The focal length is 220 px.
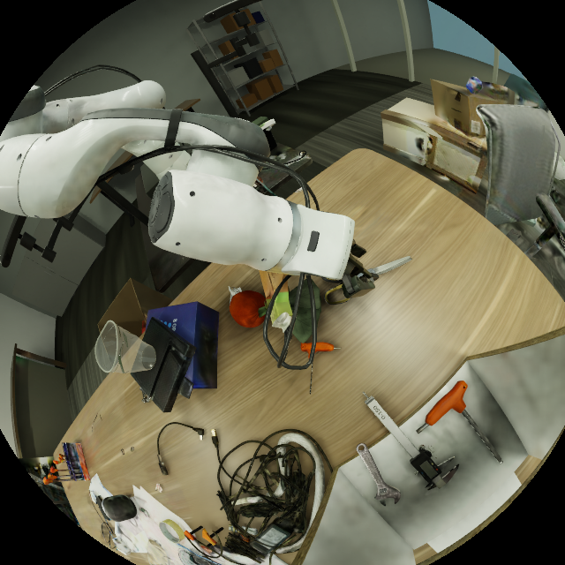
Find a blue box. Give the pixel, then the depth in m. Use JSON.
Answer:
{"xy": [190, 317], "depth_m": 0.416}

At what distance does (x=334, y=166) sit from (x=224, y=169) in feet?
1.494

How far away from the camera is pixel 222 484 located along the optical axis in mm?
324

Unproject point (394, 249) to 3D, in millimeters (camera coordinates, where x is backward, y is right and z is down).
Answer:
(-412, 232, -69)

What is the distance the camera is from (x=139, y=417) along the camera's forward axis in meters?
0.457

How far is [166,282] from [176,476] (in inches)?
21.38

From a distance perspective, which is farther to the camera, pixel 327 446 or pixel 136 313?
pixel 136 313

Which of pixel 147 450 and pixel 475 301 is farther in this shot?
pixel 147 450

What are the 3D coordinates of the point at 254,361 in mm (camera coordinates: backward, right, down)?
(-422, -56, 160)

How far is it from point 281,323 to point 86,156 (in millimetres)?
321

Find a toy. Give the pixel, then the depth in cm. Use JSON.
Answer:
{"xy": [247, 307], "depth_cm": 39.6}

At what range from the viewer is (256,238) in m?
0.196

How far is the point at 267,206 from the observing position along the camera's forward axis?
0.201 meters

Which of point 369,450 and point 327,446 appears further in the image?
point 327,446

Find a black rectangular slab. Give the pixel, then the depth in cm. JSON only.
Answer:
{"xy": [176, 368], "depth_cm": 35.6}

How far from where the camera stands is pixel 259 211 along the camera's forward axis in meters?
0.191

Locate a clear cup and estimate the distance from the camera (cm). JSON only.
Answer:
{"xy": [135, 354], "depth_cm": 33.7}

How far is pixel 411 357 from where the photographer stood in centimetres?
32.3

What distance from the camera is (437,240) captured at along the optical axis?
0.383 m

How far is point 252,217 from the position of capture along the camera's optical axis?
7.30 inches

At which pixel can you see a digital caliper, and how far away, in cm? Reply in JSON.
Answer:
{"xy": [424, 463], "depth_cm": 21.4}

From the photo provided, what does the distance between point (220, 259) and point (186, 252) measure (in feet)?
0.107
